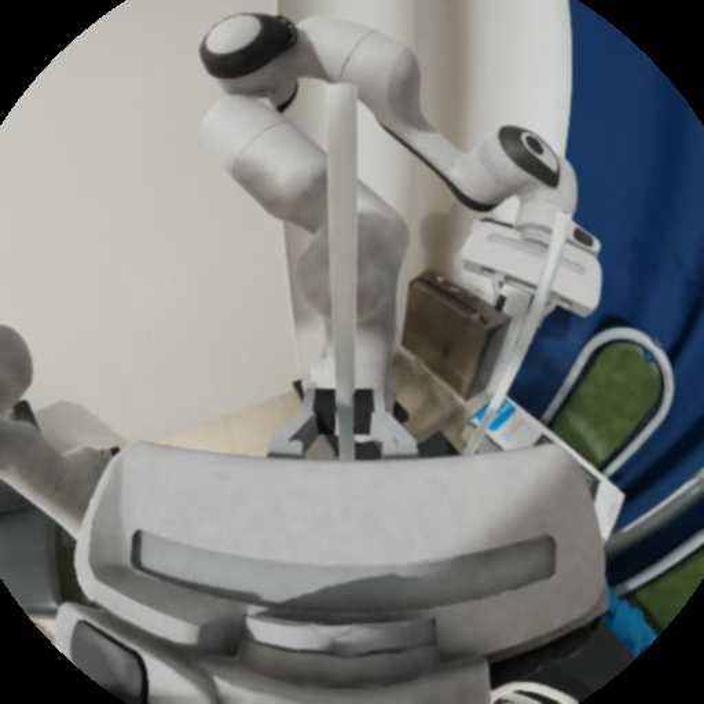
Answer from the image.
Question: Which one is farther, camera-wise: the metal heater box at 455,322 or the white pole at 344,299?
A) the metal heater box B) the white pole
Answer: A

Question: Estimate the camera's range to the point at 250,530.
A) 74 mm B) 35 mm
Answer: A

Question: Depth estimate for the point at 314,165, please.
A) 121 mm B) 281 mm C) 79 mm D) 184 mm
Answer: B

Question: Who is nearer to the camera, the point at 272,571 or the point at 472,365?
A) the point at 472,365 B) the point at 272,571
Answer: B

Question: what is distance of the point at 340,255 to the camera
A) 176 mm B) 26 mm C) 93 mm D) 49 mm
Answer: C

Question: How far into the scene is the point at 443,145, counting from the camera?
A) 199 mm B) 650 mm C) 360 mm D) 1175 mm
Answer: C

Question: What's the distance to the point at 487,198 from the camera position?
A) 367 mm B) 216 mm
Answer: A

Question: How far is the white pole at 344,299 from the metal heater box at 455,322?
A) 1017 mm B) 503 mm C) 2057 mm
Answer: A

